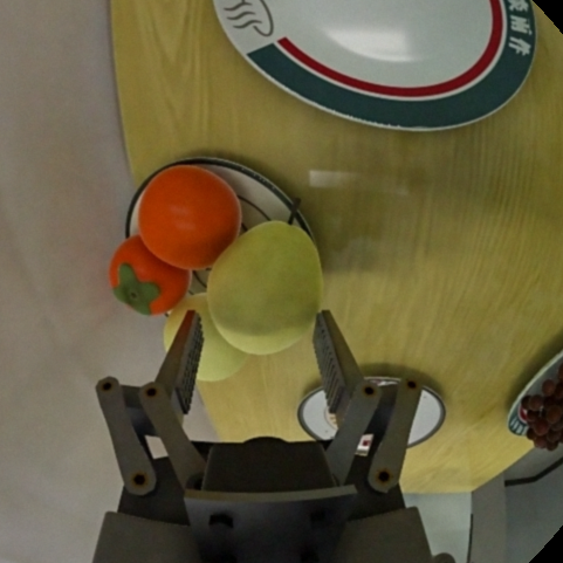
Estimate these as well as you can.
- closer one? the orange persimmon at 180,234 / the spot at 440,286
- The orange persimmon at 180,234 is closest.
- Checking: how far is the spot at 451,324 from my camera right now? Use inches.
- I'd say 8.0 inches.
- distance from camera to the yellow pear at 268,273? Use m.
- I'd estimate 0.141 metres.
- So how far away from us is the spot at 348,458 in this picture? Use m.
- 0.073 metres.
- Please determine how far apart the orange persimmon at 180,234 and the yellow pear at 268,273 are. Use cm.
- roughly 5.7 centimetres
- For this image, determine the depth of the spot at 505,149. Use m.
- Approximately 0.123 metres.
